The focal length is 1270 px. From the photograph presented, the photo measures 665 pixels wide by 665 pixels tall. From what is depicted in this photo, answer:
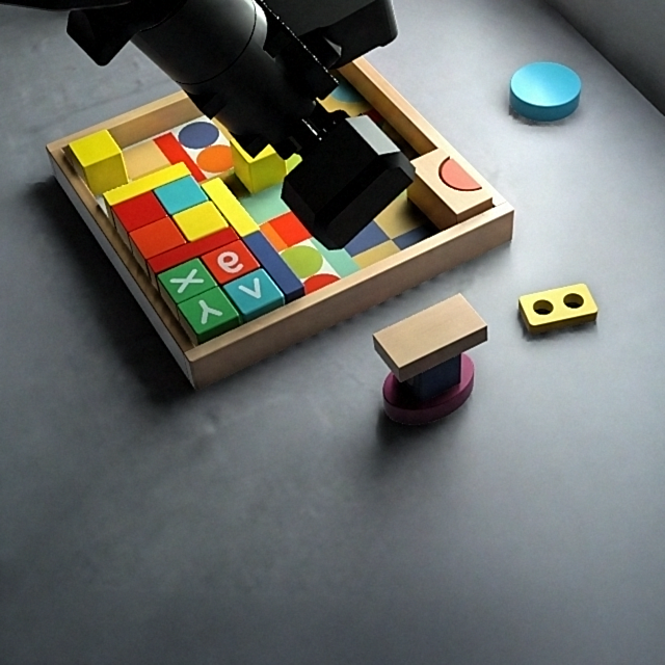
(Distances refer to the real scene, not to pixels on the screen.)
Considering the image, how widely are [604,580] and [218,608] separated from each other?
20.6cm

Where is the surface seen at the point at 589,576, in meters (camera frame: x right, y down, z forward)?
(0.137, 0.130, 0.676)

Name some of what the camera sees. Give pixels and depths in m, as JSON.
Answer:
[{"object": "red semicircle", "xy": [464, 180], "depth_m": 0.830}, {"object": "plain wooden block", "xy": [414, 339], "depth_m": 0.714}, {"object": "light blue disc", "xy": [556, 92], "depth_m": 0.913}, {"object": "light blue block", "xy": [190, 189], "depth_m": 0.840}, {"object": "green block", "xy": [200, 314], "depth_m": 0.767}, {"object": "red bar", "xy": [179, 254], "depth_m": 0.802}]

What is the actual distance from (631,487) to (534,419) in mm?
70

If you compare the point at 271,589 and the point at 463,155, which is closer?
the point at 271,589

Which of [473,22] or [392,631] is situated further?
[473,22]

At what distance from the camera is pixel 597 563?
68.1 cm

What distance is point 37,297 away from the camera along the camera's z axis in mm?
833

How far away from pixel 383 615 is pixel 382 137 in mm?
249

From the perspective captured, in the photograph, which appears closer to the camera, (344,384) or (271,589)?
(271,589)

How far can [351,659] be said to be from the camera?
653 millimetres

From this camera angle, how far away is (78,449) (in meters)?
0.751

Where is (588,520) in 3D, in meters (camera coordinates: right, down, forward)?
(0.141, 0.103, 0.699)

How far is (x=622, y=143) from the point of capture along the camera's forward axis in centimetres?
89.6

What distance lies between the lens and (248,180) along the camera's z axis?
0.867 metres

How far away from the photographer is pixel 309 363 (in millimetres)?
783

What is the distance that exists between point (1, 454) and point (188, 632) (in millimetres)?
170

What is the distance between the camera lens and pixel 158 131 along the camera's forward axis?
0.922 meters
